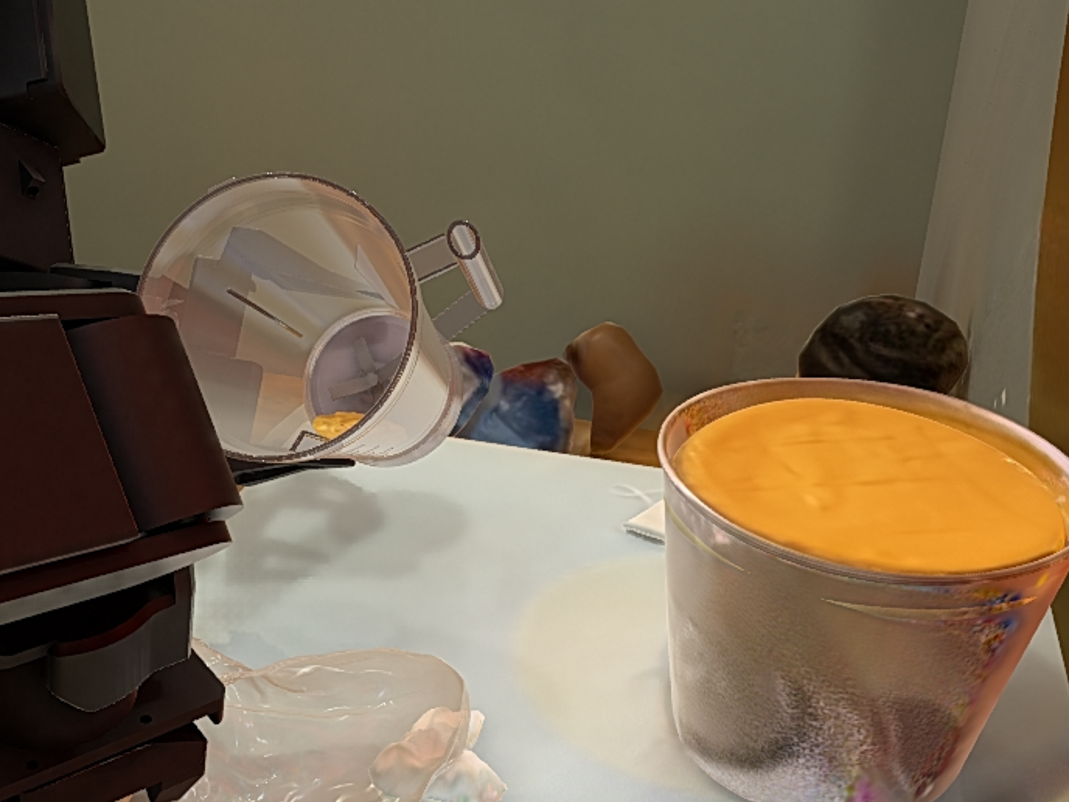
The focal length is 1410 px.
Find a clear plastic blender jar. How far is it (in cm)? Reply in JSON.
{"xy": [282, 285], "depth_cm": 74.7}
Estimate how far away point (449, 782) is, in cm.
64.8
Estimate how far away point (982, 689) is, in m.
0.633
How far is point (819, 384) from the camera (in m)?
0.763
